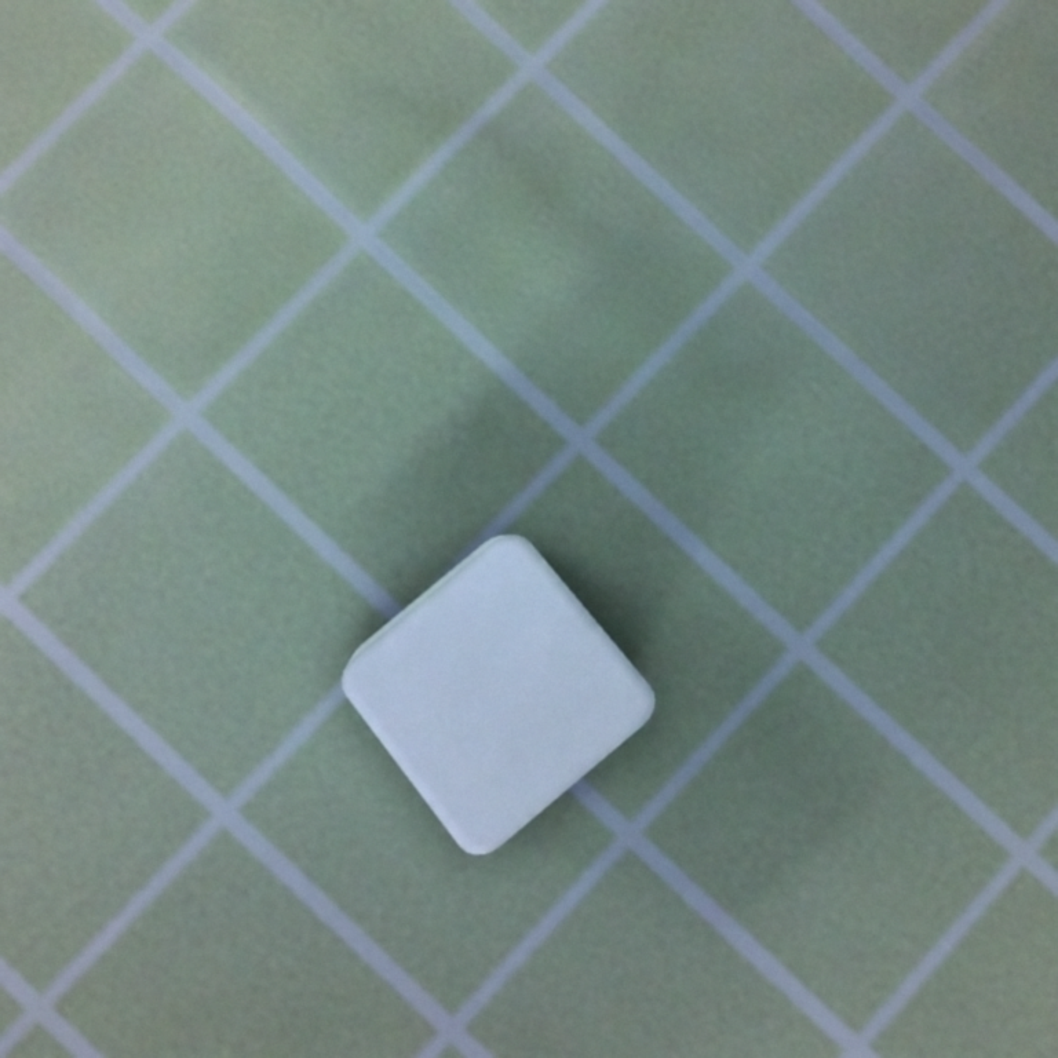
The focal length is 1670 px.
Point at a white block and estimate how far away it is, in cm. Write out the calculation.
Location: (492, 744)
Endpoints: (416, 599), (571, 786)
Size in the image = √((571 - 416)² + (786 - 599)²) = 243 px
Actual size ≈ 3.3 cm
Distance from the camera = focal length × actual size / size in the image = 1670 × 3.3 / 243 = 22.7 cm
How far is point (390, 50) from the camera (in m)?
0.267
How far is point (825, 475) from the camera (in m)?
0.263
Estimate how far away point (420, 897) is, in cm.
25.3
